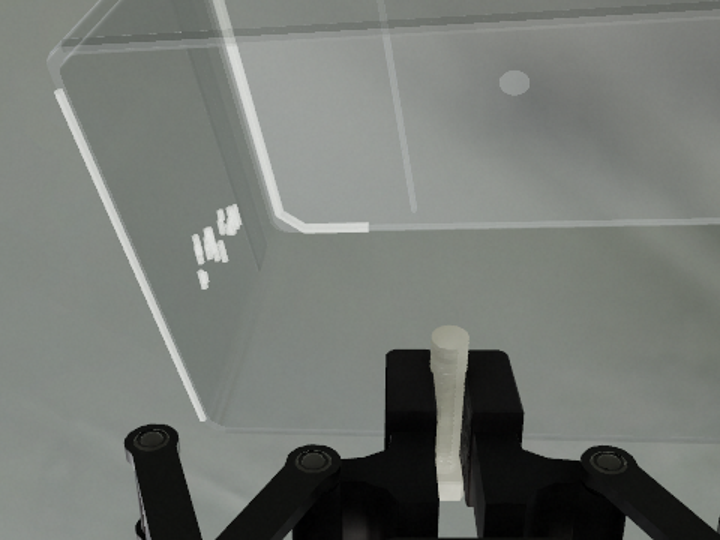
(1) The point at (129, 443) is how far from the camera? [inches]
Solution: 5.9 inches
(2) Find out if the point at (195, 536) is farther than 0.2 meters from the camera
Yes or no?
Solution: No
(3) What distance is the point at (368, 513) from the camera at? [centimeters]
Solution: 14.9 centimeters
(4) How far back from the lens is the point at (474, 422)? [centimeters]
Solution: 15.6 centimeters
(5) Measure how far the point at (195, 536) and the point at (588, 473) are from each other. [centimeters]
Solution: 5.3 centimeters
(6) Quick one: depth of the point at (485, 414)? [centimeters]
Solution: 15.5 centimeters
